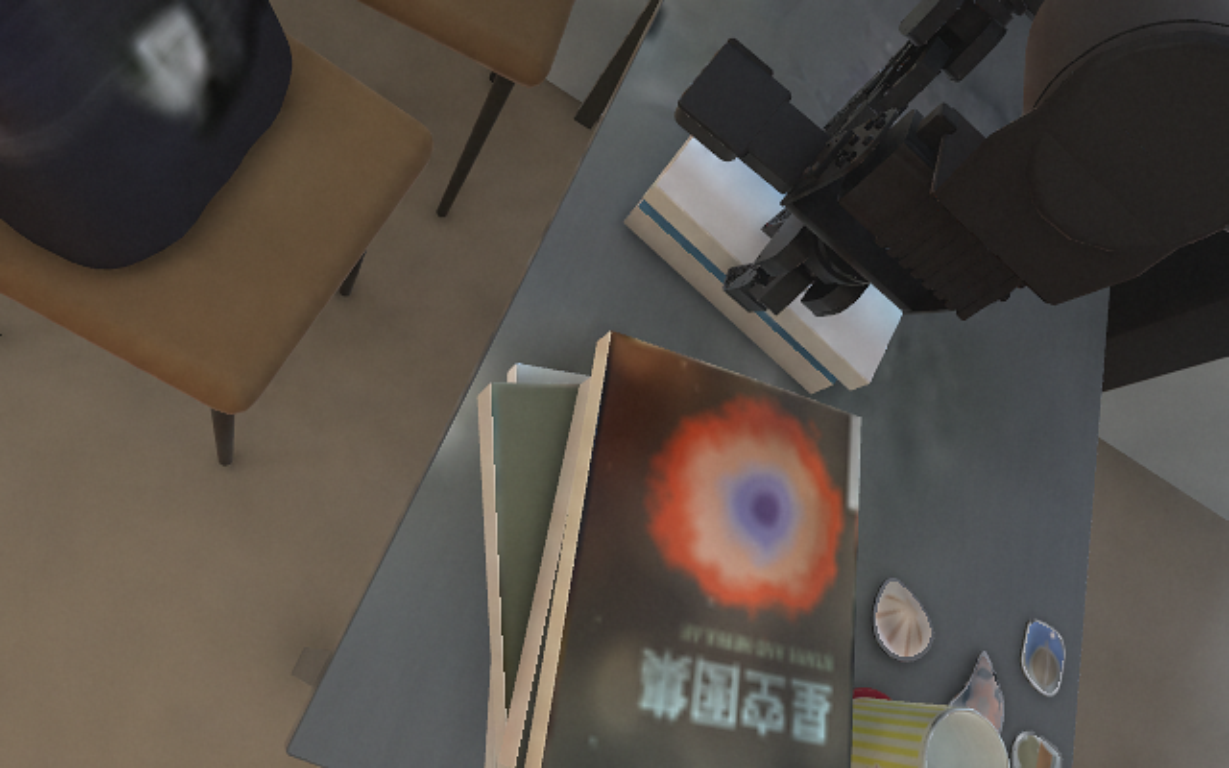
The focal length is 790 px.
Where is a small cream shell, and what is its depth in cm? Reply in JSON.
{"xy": [903, 634], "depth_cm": 64.3}
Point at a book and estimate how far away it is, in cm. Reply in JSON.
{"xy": [540, 609], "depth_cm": 39.9}
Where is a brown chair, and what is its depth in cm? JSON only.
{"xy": [523, 31], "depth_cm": 100.2}
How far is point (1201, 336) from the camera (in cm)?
96.7
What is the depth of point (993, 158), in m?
0.273
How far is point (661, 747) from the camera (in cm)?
37.0
